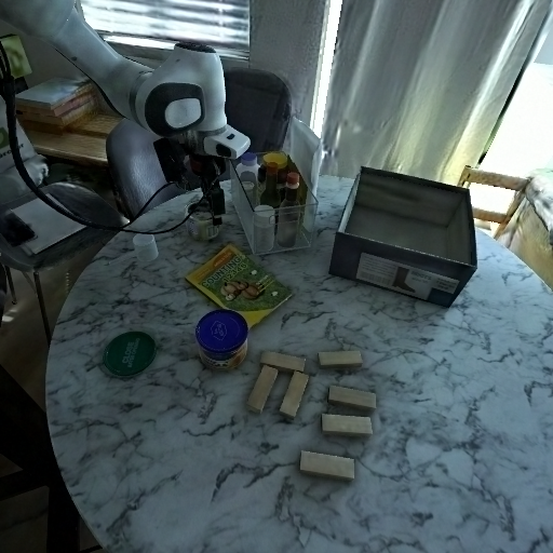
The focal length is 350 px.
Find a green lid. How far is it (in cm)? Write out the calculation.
Location: (130, 348)
Opposite edges: (103, 353), (156, 353)
Span in pixels = 156 - 103 = 53 px
Physical span ≈ 9.0 cm
Distance from the camera = focal length * physical span / span in pixels = 350 * 9.0 / 53 = 59.4 cm
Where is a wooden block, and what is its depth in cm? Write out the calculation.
Location: (255, 401)
Opposite edges: (252, 410), (271, 367)
Span in pixels = sqrt((271 - 252)^2 + (410 - 367)^2) = 47 px
Physical span ≈ 7.7 cm
Distance from the camera = focal length * physical span / span in pixels = 350 * 7.7 / 47 = 57.3 cm
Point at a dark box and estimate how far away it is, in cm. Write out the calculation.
Location: (387, 247)
Opposite edges: (341, 215), (476, 253)
Span in pixels = sqrt((476 - 341)^2 + (253 - 215)^2) = 140 px
Physical span ≈ 28.6 cm
Distance from the camera = focal length * physical span / span in pixels = 350 * 28.6 / 140 = 71.5 cm
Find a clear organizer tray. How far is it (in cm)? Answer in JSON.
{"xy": [279, 238], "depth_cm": 79.5}
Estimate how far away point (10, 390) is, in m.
0.770
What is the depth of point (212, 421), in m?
0.541
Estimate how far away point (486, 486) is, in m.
0.500
